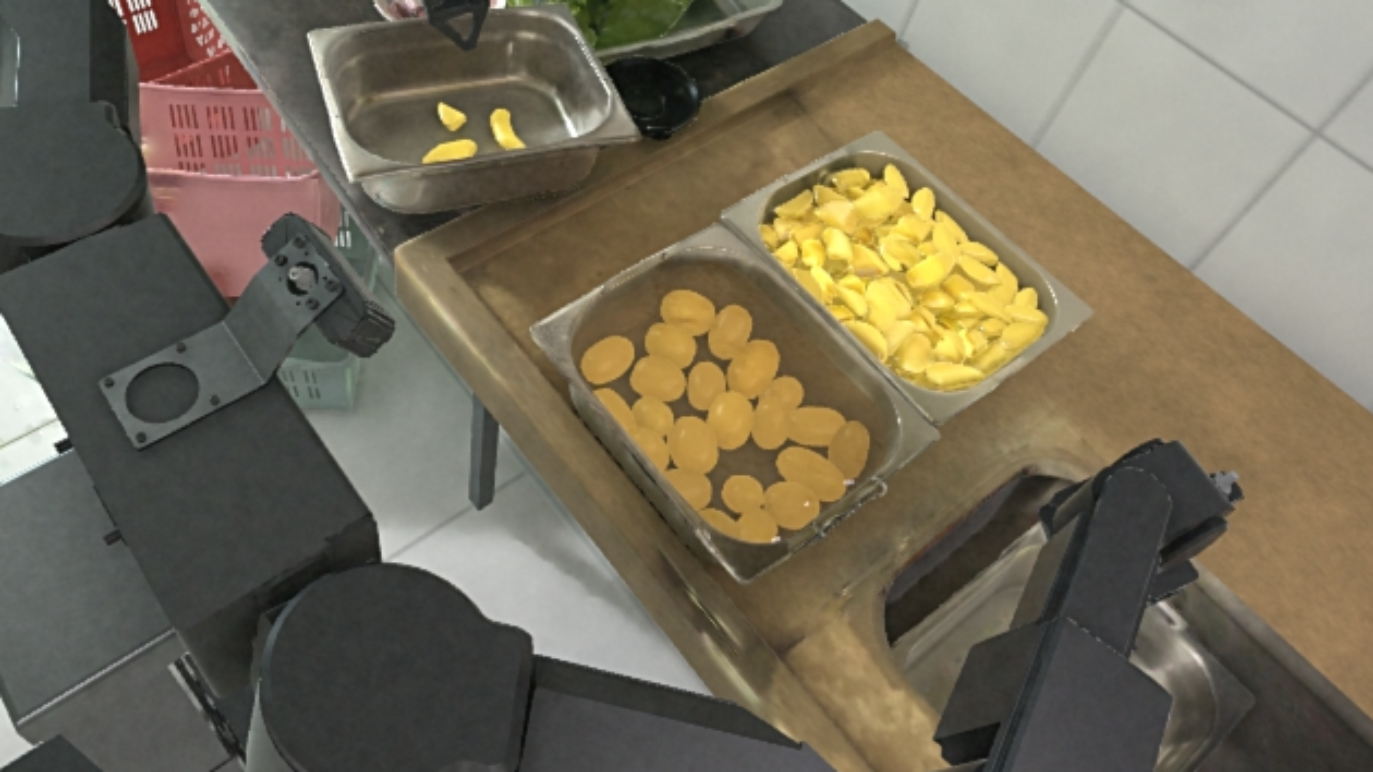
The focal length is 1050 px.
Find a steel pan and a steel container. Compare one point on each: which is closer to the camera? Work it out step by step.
Steel pan: pixel (389, 88), depth ≈ 131.4 cm
Steel container: pixel (728, 469), depth ≈ 99.5 cm
Comparison: 99.5 < 131.4
Closer to the camera: steel container
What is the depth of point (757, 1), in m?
1.488
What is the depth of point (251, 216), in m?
1.843
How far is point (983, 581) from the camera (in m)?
1.126
